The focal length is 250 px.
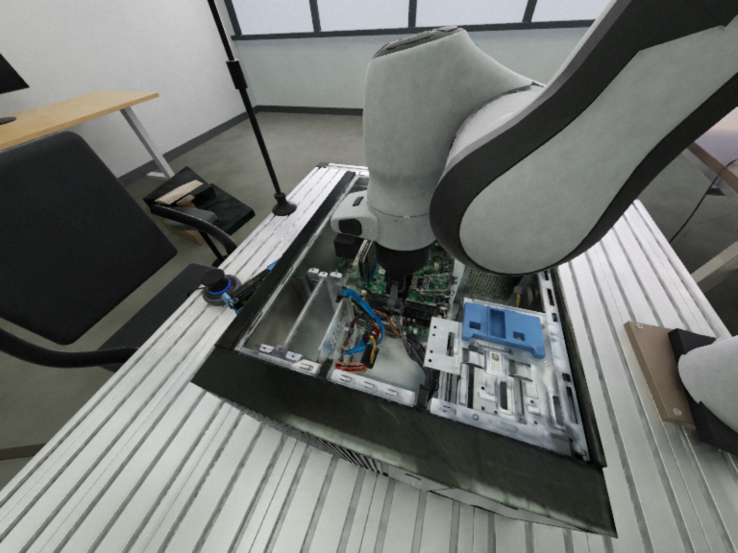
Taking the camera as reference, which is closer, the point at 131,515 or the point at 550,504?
the point at 550,504

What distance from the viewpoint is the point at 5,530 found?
1.020ft

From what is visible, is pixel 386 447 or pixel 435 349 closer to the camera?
pixel 386 447

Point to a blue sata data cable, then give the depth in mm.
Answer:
(349, 293), 270 mm

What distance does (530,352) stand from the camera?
25.5cm

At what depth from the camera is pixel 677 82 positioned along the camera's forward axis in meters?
0.092

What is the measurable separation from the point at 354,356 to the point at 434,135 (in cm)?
34.5

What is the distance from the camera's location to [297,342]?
30.5 centimetres

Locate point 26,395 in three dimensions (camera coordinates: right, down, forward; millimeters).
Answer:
(-1621, 562, 1177)

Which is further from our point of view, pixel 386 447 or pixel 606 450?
pixel 606 450

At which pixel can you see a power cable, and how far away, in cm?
(369,351), 28.5 cm

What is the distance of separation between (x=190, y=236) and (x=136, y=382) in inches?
67.17

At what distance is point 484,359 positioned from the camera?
0.253 m

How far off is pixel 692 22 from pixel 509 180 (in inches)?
2.65

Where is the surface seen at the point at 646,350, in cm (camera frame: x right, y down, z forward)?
(44.8, 12.0, 40.2)

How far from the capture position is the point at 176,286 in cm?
96.4

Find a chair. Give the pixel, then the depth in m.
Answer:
(89, 268), 0.752 m

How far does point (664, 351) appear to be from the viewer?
399 mm

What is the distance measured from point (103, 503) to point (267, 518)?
0.221 meters

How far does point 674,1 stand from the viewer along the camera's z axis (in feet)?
0.272
